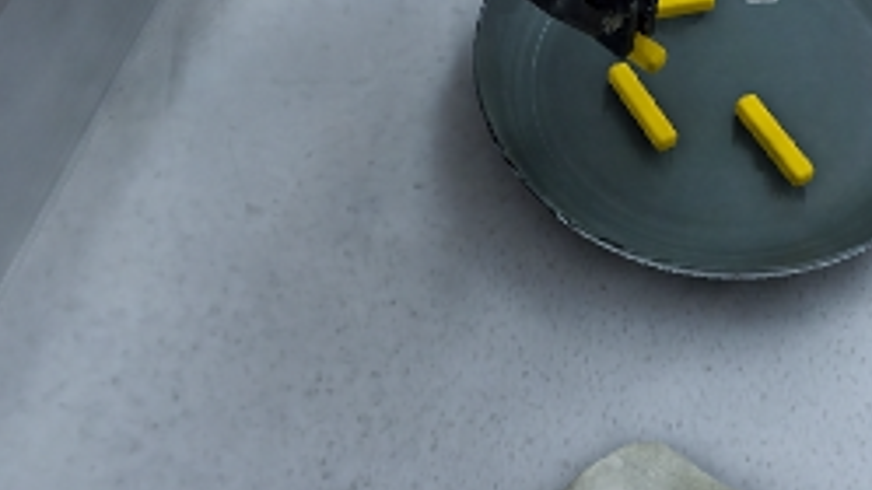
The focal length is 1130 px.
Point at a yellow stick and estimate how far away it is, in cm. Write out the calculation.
Pixel: (765, 124)
Edge pixels: (741, 98), (806, 181)
Size in pixels = √((806 − 741)² + (181 − 98)²) = 105 px
Actual size ≈ 5.3 cm
Depth = focal length × actual size / size in pixels = 1130 × 5.3 / 105 = 57.0 cm
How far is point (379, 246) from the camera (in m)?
0.561
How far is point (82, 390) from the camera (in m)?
0.539
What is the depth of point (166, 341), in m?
0.547
